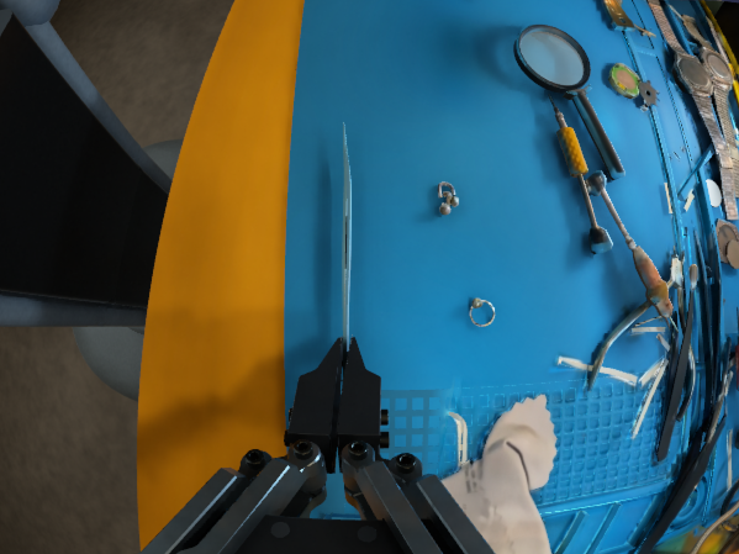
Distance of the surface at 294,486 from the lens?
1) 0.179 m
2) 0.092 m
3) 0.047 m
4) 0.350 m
2
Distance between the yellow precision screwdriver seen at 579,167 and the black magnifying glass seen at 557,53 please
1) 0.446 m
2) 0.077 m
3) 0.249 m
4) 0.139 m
2
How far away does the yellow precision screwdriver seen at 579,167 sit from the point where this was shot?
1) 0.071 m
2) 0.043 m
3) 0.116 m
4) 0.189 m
4
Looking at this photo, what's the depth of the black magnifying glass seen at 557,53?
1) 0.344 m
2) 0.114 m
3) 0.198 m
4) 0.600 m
3
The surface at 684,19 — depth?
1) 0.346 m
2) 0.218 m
2
